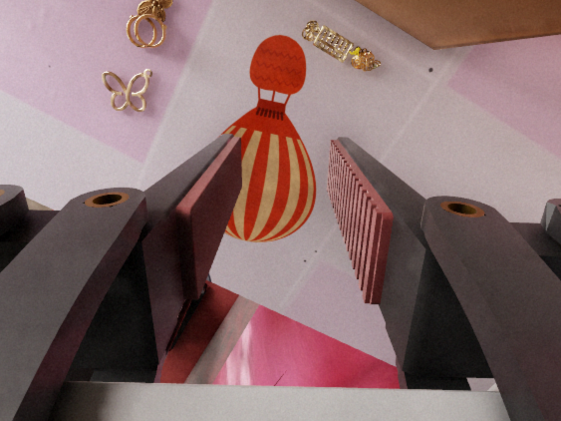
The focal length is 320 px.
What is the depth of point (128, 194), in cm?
5.0
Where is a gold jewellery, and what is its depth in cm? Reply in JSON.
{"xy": [359, 49], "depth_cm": 13.1}
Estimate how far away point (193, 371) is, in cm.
69.6
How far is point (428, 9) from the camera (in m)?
0.09
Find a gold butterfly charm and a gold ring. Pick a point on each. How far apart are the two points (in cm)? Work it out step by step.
Gold butterfly charm: at (128, 93), depth ≈ 14.0 cm
Gold ring: at (137, 32), depth ≈ 12.9 cm
Offset in the image plane ≈ 2.4 cm
Depth offset = 14.0 - 12.9 = 1.1 cm
Total distance = sqrt(offset in the image plane^2 + depth offset^2) = sqrt(2.4^2 + 1.1^2) = 2.6 cm
